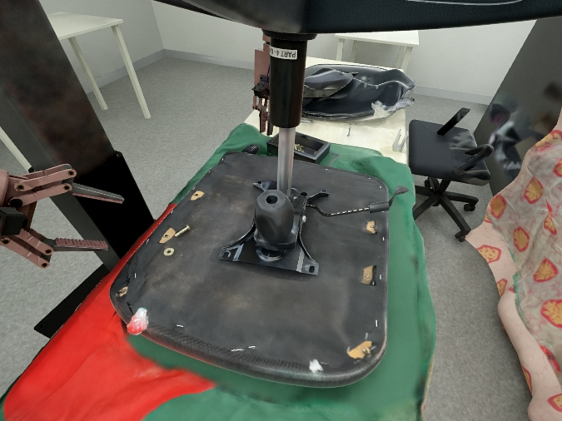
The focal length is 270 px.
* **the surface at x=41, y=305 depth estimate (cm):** 133.9
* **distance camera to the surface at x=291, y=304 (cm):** 41.6
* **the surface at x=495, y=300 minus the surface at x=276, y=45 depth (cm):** 98.4
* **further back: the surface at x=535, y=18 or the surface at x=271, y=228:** surface at x=271, y=228
